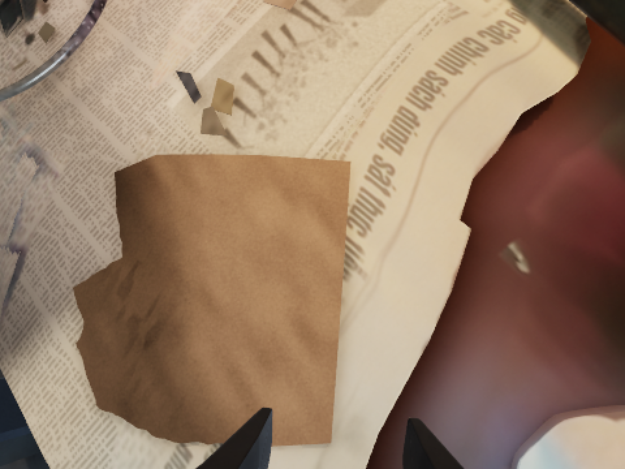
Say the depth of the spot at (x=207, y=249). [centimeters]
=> About 21.8 centimeters.
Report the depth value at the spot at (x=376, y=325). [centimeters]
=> About 20.2 centimeters.
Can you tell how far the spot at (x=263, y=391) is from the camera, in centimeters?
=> About 19.9 centimeters.
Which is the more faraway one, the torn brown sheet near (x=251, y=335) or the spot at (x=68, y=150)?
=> The spot at (x=68, y=150).
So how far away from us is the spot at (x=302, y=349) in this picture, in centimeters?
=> About 20.0 centimeters.
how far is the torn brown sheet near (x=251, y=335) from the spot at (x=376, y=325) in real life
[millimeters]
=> About 68 millimeters.
